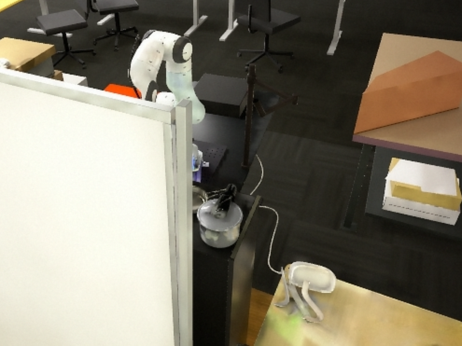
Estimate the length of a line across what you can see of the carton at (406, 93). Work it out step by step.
True size ≈ 31.2 cm
Opposite edges: (400, 66), (413, 119)
Size in the image = √((413 − 400)² + (119 − 66)²) = 55 px
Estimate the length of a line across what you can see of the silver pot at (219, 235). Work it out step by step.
True size ≈ 10.8 cm
Opposite edges: (200, 235), (237, 236)
Size in the image = √((237 − 200)² + (236 − 235)²) = 37 px
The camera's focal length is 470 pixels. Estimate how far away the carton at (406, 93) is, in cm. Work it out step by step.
Distance from the camera = focal length × true size ÷ size in the image = 470 × 31.2 ÷ 55 = 266.6 cm
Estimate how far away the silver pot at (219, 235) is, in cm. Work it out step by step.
Distance from the camera = focal length × true size ÷ size in the image = 470 × 10.8 ÷ 37 = 137.2 cm
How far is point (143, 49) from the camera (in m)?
1.76
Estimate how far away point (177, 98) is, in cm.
202.2
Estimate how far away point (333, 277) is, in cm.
181.7
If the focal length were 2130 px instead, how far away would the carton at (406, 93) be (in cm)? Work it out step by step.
Distance from the camera = focal length × true size ÷ size in the image = 2130 × 31.2 ÷ 55 = 1208.3 cm
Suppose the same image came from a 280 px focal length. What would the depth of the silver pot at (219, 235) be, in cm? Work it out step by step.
Distance from the camera = focal length × true size ÷ size in the image = 280 × 10.8 ÷ 37 = 81.7 cm
